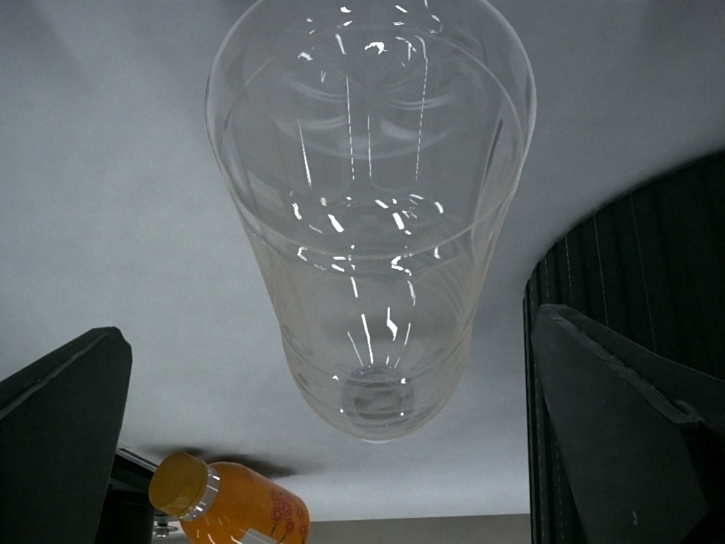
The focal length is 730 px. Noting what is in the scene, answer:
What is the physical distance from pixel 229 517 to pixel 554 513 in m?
0.331

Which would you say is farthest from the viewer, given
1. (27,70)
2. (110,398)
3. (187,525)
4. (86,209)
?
(187,525)

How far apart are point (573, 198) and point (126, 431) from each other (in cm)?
34.1

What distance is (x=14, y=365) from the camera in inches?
13.89

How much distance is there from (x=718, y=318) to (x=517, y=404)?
0.791ft

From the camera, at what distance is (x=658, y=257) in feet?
0.662

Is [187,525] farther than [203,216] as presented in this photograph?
Yes

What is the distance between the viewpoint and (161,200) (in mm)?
224

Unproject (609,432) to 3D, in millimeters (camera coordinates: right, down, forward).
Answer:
(38, 24, 111)

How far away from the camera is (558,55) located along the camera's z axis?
0.559 feet

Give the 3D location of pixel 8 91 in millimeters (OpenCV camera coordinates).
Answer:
(-88, -45, 180)

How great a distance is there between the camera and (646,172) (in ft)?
0.698

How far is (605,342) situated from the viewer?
0.386 feet

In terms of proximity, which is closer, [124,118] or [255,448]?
[124,118]

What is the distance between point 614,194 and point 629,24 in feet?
0.232

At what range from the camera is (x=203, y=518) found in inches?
19.49

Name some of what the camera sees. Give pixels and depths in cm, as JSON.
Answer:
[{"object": "unlabeled clear plastic bottle", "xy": [372, 309], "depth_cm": 15.2}]

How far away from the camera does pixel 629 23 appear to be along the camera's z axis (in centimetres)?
16.2
